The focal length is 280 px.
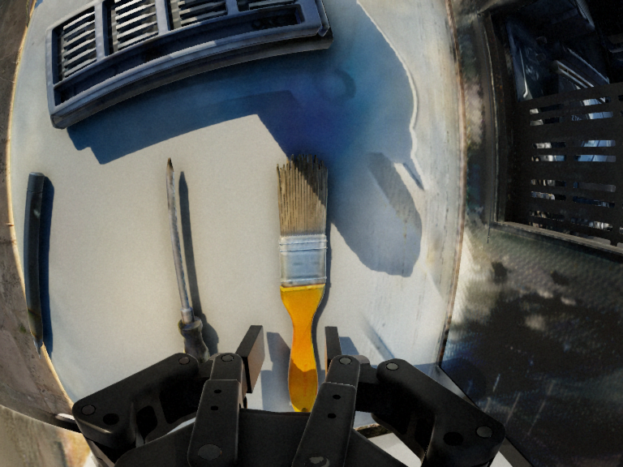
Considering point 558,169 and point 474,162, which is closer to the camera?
point 558,169

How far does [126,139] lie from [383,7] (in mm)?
185

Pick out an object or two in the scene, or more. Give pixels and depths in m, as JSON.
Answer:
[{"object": "dark grey rod", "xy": [33, 316], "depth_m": 0.126}, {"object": "paint brush", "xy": [305, 208], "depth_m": 0.152}]

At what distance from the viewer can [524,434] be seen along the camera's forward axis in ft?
0.324

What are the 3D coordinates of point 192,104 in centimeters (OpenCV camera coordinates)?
(-6.6, -7.2, 13.8)

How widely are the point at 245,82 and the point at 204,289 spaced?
12.2 centimetres

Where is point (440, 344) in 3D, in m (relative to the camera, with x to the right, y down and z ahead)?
(0.102, 0.088, 0.198)

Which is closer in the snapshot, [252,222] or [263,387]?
[252,222]

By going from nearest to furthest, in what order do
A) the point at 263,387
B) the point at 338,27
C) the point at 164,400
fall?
1. the point at 164,400
2. the point at 338,27
3. the point at 263,387

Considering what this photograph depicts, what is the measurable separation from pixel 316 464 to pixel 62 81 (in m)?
0.191

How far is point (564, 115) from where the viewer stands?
95 mm

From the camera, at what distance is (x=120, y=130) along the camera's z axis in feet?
0.429

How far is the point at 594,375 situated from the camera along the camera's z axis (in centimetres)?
6.8

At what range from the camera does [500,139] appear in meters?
0.134

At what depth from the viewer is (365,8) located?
0.145 m

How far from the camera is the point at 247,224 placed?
0.155 m

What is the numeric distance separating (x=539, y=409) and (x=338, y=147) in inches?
7.39

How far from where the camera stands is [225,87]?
140mm
